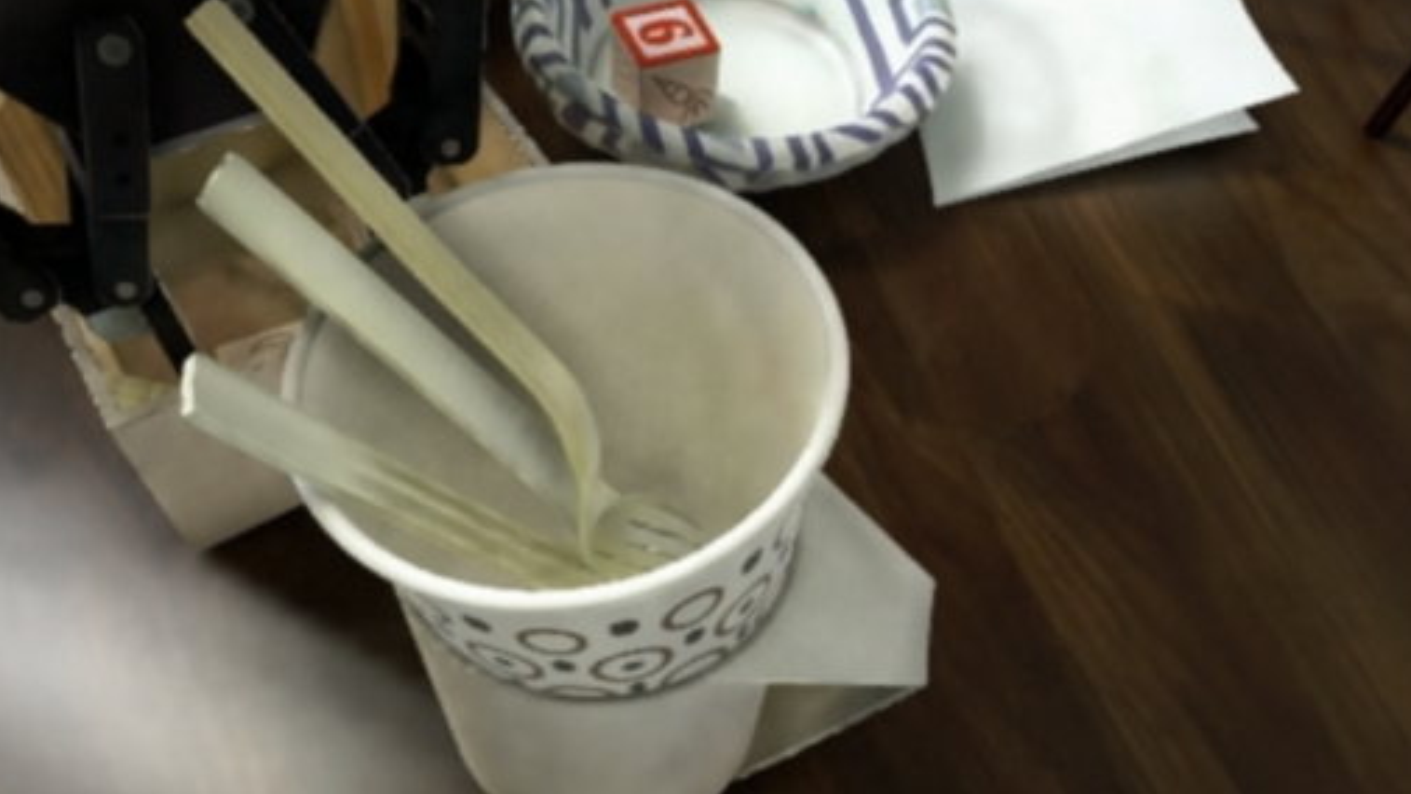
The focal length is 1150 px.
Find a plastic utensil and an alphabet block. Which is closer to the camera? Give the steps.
Plastic utensil: pixel (479, 398), depth ~ 20.3 cm
Alphabet block: pixel (683, 68), depth ~ 38.2 cm
Comparison: 20.3 < 38.2
Closer: plastic utensil
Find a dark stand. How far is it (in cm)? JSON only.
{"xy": [1401, 99], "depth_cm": 41.0}
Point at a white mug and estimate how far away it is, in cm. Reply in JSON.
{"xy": [616, 753], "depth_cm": 22.2}
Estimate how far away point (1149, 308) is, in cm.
38.3
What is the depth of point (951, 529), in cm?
33.9
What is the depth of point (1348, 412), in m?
0.37
